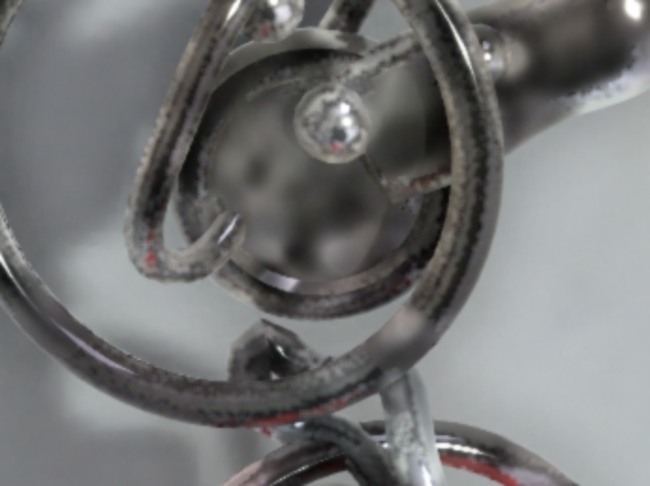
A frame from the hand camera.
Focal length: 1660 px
1. Give me the range from the camera to point (x=47, y=184).
118 mm.
2. Ranking point (x=607, y=139) and point (x=553, y=102) by distance from the camera, which comes out farther?
Point (x=607, y=139).
3. Give me the depth of point (x=111, y=241).
119 mm.
4. For this image, determine the depth of point (x=151, y=74).
115 mm.
